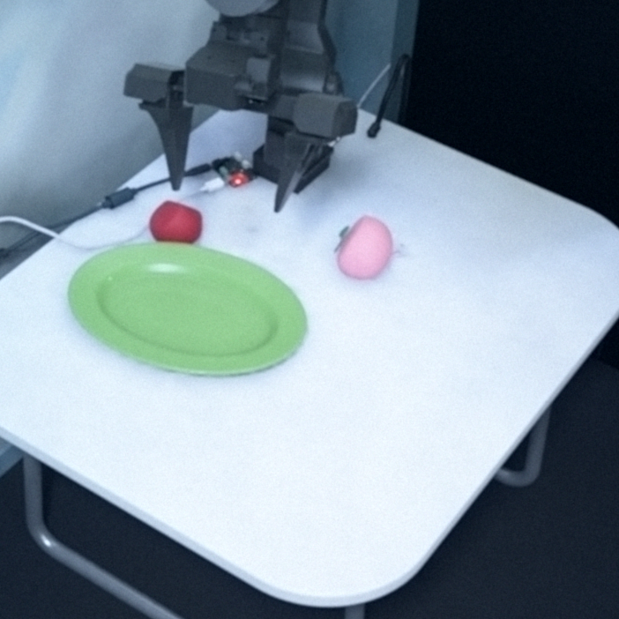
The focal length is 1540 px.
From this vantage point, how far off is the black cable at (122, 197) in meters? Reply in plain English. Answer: The depth of the black cable at (122, 197) is 1.56 meters.
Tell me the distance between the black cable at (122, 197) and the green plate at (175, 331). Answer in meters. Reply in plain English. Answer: The direct distance between the black cable at (122, 197) and the green plate at (175, 331) works out to 0.20 meters.
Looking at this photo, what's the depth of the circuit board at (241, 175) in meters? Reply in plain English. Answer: The circuit board at (241, 175) lies at roughly 1.61 meters from the camera.
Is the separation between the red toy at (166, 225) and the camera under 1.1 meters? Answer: No
